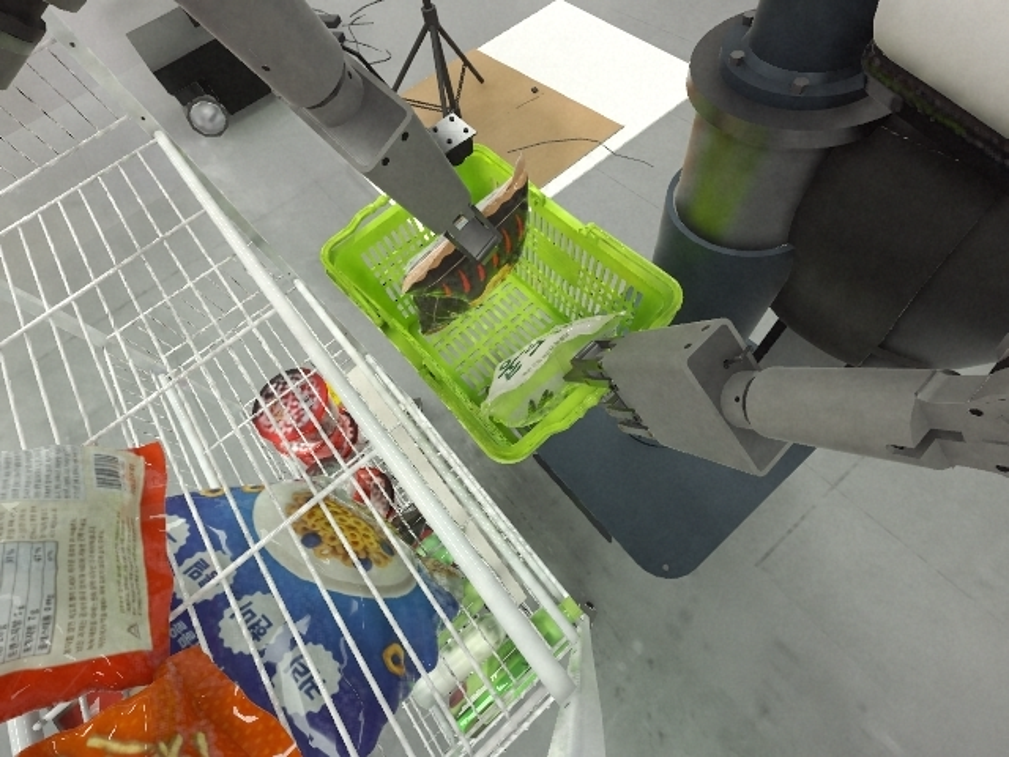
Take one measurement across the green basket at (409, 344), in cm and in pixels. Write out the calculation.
Physical span ≈ 25.1 cm
Edges: (412, 365), (576, 219)
Span in pixels = sqrt((576 - 412)^2 + (365 - 219)^2) = 220 px
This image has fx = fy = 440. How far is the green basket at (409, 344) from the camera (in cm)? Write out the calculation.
Distance from the camera = focal length * physical span / span in pixels = 440 * 25.1 / 220 = 50.2 cm
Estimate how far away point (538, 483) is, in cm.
116.8
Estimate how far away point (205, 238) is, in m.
1.806
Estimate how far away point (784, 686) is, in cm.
91.0
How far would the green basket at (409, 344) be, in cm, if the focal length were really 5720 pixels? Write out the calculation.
Distance from the camera = focal length * physical span / span in pixels = 5720 * 25.1 / 220 = 652.6 cm
